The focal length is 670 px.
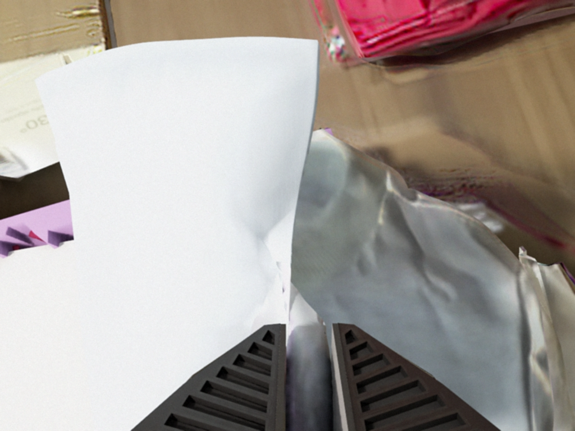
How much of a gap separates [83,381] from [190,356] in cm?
14.3

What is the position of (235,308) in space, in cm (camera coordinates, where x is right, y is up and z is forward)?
(-1.2, -2.2, 15.4)

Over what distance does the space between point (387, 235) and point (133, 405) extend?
4.89 inches

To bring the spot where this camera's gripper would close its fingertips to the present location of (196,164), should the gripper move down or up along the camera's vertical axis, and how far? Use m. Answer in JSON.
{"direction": "up", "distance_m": 0.046}

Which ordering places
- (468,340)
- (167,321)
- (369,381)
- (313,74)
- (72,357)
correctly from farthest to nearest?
1. (72,357)
2. (468,340)
3. (167,321)
4. (313,74)
5. (369,381)

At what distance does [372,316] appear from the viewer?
25.1cm

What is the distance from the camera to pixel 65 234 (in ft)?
1.000

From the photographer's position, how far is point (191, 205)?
150 millimetres

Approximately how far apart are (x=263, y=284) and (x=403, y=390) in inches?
1.91

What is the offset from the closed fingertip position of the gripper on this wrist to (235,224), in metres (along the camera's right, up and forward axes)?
(-0.016, 0.032, 0.015)

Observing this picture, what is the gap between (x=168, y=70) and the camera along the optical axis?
0.485 feet

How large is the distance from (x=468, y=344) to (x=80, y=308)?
0.140 m

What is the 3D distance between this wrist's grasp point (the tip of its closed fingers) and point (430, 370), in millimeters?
126

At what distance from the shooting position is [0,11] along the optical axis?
371 mm

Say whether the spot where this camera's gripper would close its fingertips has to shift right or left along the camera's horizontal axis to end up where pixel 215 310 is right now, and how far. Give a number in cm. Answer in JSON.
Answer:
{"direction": "left", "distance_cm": 2.1}

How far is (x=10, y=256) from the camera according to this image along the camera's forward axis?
0.994 feet

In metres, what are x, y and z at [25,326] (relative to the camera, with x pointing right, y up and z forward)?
(-0.115, -0.049, 0.294)

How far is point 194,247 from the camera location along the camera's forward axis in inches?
6.06

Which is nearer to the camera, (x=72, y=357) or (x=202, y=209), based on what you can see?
(x=202, y=209)

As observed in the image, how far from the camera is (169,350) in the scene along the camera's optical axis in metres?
0.162

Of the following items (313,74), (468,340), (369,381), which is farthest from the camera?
(468,340)

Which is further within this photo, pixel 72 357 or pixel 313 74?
pixel 72 357

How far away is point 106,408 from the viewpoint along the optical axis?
0.178 metres

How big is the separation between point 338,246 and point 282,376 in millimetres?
145

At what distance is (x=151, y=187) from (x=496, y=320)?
0.488ft

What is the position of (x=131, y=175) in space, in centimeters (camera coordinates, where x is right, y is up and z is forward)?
(-3.8, 1.0, 16.3)
